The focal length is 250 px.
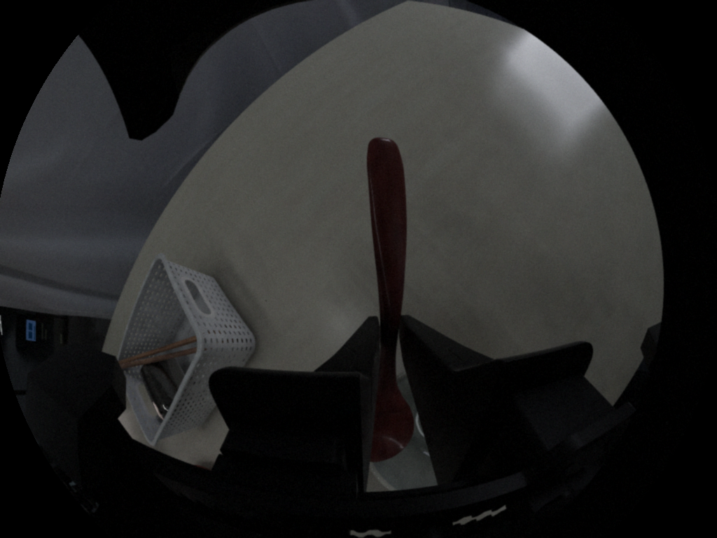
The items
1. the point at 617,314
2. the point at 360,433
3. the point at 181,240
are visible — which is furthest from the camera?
the point at 181,240

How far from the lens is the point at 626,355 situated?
13.8 centimetres

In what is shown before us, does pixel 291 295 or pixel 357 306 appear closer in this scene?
pixel 357 306

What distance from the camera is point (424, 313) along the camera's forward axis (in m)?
0.217

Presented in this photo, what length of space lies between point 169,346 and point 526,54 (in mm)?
678

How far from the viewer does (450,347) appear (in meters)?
0.071

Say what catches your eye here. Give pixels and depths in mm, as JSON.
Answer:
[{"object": "white basket", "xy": [212, 313], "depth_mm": 229}, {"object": "red wooden spoon", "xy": [386, 162], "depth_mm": 92}, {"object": "brown wooden chopstick", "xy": [154, 359], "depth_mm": 238}]

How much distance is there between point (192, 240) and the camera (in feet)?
1.113

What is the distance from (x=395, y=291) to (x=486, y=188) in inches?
7.47

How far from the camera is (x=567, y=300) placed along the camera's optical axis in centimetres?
17.6

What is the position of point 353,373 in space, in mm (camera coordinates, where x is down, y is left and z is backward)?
(17, 1, -38)

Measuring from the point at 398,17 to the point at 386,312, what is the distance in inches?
23.45

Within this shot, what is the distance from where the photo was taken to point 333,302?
0.245 metres

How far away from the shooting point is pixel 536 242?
19.6 cm

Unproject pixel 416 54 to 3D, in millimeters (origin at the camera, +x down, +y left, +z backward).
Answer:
(-339, -93, -290)

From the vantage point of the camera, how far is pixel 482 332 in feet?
0.648

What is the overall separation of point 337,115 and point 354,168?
10.4 centimetres

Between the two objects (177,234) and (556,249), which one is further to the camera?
(177,234)
